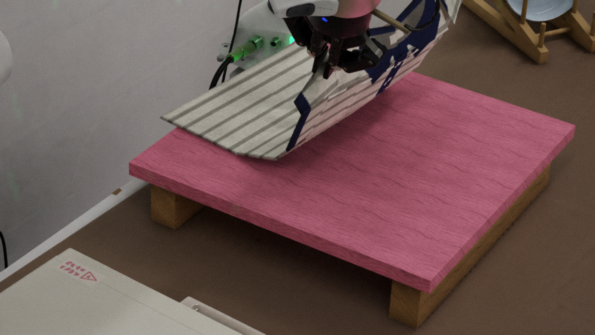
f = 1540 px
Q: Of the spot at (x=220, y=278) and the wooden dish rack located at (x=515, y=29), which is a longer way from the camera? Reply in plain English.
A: Of the spot at (x=220, y=278) and the wooden dish rack located at (x=515, y=29), the more distant from the viewpoint is the wooden dish rack located at (x=515, y=29).
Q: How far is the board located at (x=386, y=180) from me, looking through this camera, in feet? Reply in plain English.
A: The camera sees the board located at (x=386, y=180) at a depth of 6.6 ft.
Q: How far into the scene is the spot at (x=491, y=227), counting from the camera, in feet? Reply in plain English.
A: Seen from the camera, the spot at (x=491, y=227) lies at a depth of 6.7 ft.
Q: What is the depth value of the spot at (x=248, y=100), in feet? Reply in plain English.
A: The range from the camera to the spot at (x=248, y=100) is 7.1 ft.
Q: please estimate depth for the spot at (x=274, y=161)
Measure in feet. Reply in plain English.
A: Relative to the camera, the spot at (x=274, y=161) sits at a depth of 6.7 ft.
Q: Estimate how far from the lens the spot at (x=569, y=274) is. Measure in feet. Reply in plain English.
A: From the viewpoint of this photo, the spot at (x=569, y=274) is 6.6 ft away.
